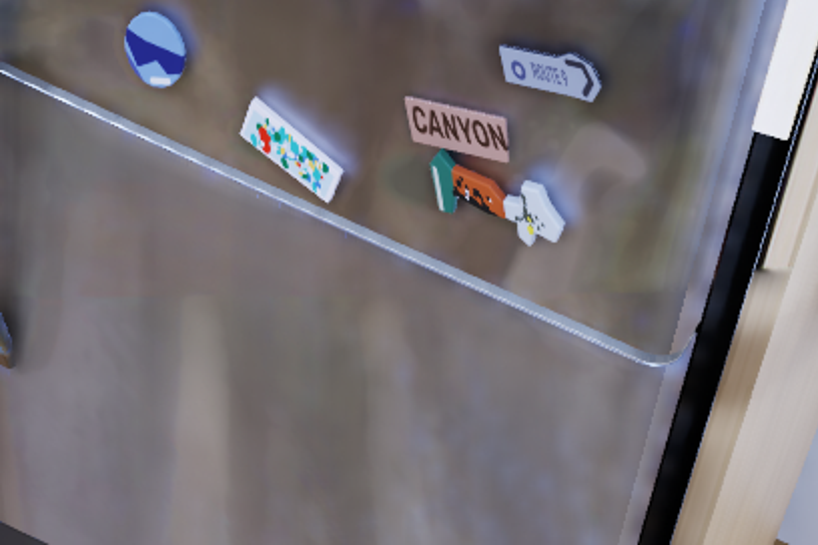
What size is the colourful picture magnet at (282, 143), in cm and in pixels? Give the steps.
Physical span: about 9.2 cm
Endpoints: (246, 114), (336, 186)
Span in pixels = sqrt((336 - 246)^2 + (186 - 114)^2) = 115 px
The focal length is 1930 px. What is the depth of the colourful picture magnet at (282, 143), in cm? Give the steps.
Depth = focal length * physical span / span in pixels = 1930 * 9.2 / 115 = 154.4 cm
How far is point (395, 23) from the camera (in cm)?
142.0
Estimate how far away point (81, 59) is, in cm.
161.7
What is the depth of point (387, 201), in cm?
155.0
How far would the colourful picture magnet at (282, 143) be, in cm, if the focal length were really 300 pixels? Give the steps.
Depth = focal length * physical span / span in pixels = 300 * 9.2 / 115 = 24.0 cm
